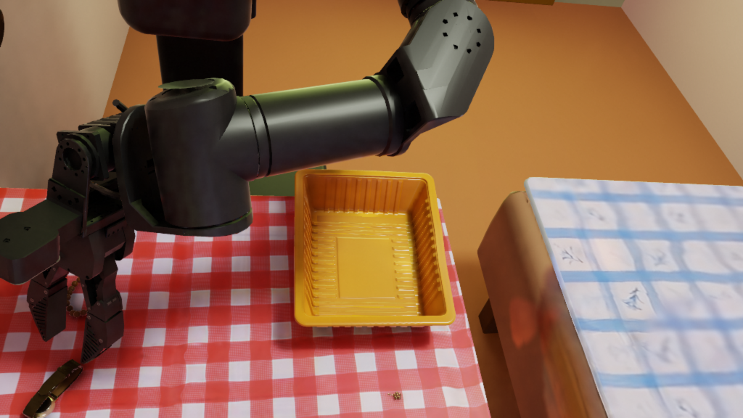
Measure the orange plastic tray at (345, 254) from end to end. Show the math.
Real size ≈ 20.3 cm
Endpoints: (293, 248), (443, 248)
Apparent size = 443 - 293 = 150 px
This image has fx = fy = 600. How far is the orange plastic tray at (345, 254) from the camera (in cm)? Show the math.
Depth = focal length * real size / apparent size = 600 * 20.3 / 150 = 81.2 cm
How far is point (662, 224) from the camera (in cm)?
135.2
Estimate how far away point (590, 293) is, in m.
1.191
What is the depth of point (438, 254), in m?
0.806
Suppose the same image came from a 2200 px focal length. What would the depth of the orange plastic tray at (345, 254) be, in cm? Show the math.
Depth = focal length * real size / apparent size = 2200 * 20.3 / 150 = 297.7 cm
